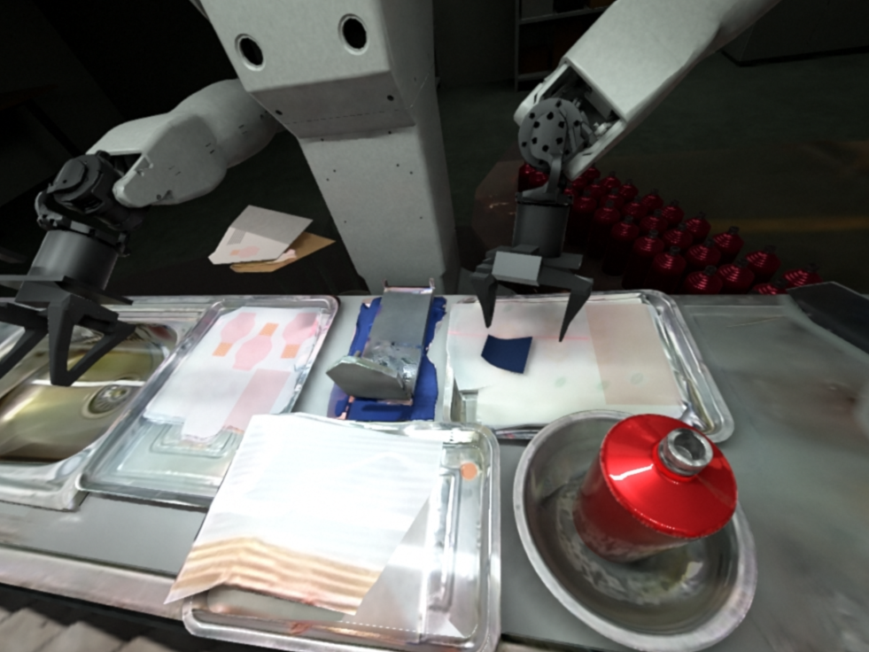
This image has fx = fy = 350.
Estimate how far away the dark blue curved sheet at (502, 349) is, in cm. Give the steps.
Actual size ≈ 6.4 cm
Edges: (484, 345), (527, 355)
Size in the image = √((527 - 484)² + (355 - 345)²) = 44 px
Depth = focal length · actual size / size in the image = 350 · 6.4 / 44 = 50.9 cm
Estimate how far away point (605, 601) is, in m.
0.32
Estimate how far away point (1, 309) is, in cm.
36.0
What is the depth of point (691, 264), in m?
0.99
